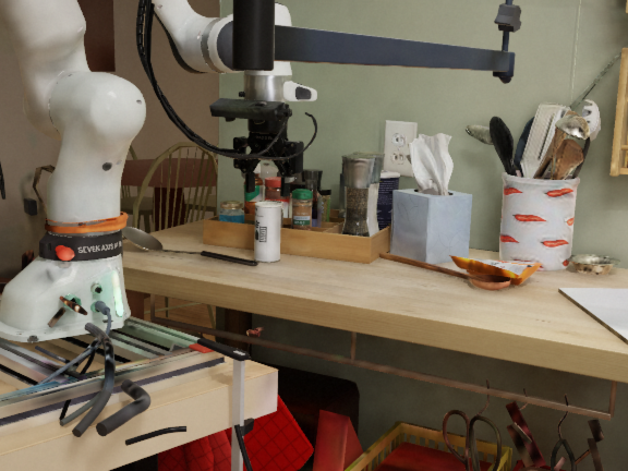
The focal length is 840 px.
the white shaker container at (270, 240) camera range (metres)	1.58
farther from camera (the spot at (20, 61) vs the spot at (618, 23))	spot at (618, 23)
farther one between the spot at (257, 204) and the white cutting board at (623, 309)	spot at (257, 204)
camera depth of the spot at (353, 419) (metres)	1.80
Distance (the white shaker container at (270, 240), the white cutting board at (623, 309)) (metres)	0.63
